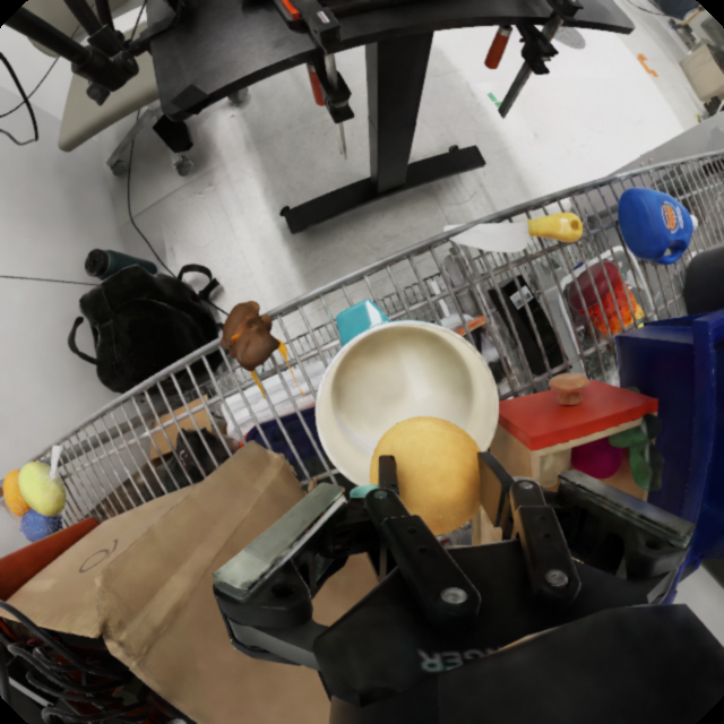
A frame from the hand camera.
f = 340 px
required vertical gripper shift to the yellow-green ball seen at (45, 490), wrist frame - down 115 millimetres
forward distance from the fingertips along the approach axis to the yellow-green ball seen at (45, 490) - 77 millimetres
L/R offset from the fingertips to the blue detergent bottle seen at (649, 227) - right 222 millimetres
side offset from the fingertips to the yellow-green ball seen at (45, 490) - left 426 millimetres
wrist image vertical delta from the tool axis to the blue detergent bottle seen at (649, 227) - up 168 millimetres
the blue detergent bottle seen at (649, 227) distance along gripper axis - 79 millimetres
